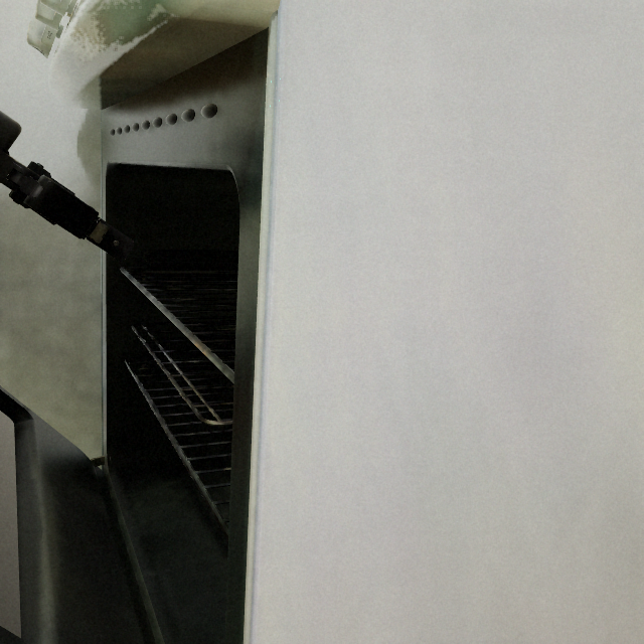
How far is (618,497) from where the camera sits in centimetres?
43.9

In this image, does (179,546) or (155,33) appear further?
(179,546)

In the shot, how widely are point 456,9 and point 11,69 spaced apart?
0.682 metres

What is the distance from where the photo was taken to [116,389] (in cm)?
87.0

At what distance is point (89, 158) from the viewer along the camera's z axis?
884 mm

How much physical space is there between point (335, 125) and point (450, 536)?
23.2 centimetres

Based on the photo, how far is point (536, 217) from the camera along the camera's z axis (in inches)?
14.41

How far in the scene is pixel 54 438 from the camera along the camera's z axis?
0.789m

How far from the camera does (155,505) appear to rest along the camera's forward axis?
2.577 feet

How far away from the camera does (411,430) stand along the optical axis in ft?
1.189

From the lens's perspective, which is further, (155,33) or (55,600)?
(55,600)

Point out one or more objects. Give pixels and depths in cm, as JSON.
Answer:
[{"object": "oven rack", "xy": [191, 335], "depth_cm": 50.8}, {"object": "wire rack", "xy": [153, 354], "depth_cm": 66.1}]

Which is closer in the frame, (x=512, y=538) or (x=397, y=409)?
(x=397, y=409)

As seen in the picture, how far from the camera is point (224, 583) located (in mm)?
646

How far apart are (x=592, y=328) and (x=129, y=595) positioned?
0.427 metres

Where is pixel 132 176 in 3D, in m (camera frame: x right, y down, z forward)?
(-0.223, -0.171, 0.820)

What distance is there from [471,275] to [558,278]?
0.058 m

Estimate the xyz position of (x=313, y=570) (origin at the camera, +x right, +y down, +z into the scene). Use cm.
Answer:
(-0.4, 12.7, 35.7)
